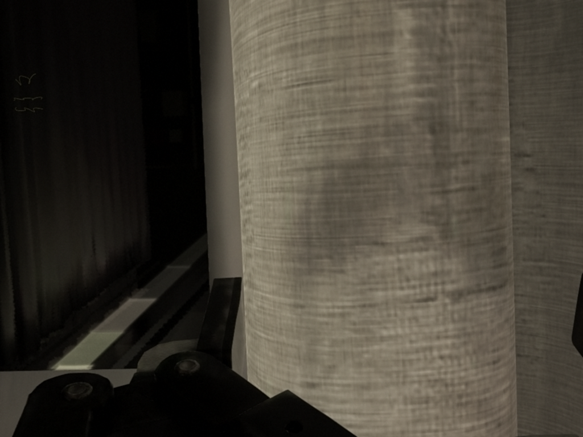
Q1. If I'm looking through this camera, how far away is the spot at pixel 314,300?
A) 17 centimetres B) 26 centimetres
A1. A) 17 centimetres

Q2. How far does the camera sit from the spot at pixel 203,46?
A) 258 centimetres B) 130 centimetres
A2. B) 130 centimetres

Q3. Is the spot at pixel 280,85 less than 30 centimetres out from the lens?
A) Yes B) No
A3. A) Yes

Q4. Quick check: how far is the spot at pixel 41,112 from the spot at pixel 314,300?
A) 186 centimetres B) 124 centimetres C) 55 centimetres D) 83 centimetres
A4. B) 124 centimetres

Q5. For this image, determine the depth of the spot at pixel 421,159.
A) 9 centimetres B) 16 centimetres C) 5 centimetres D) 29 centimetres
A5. B) 16 centimetres

